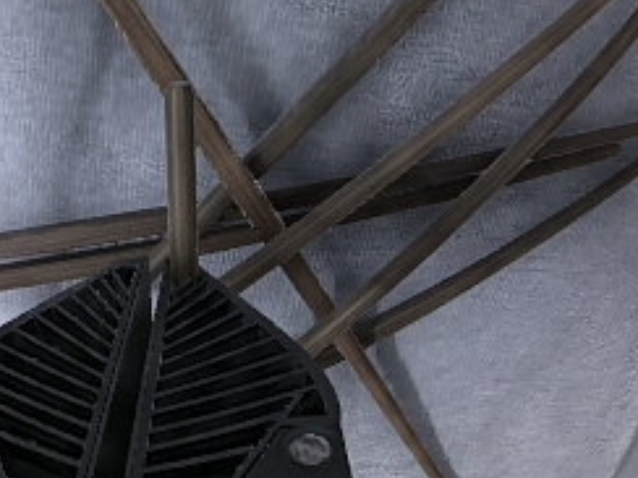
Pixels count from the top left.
**What's the range from the camera to the point at (43, 416)?
(A) 17mm (B) 32mm (C) 60mm**
(C) 60mm

**Where along the depth axis is the brown chopstick seen at (179, 95), counting from the camera?
(A) 42mm (B) 78mm (C) 146mm (D) 22mm**
(B) 78mm

**Work out how far the point at (163, 231) is from the camera's viewpoint.
(A) 133mm (B) 91mm**
(A) 133mm

**Along the viewing direction, how far away is the point at (150, 50)?
(A) 51mm (B) 101mm**
(B) 101mm

**Camera-wise, the point at (309, 121) or the point at (186, 97), which is closer?
(A) the point at (309, 121) (B) the point at (186, 97)**
(B) the point at (186, 97)

**What distance separates the point at (322, 377) from the camera?
(A) 72mm (B) 50mm (C) 102mm**
(A) 72mm

**Need depth of the point at (456, 288) from the camera.
(A) 154mm (B) 95mm**
(A) 154mm

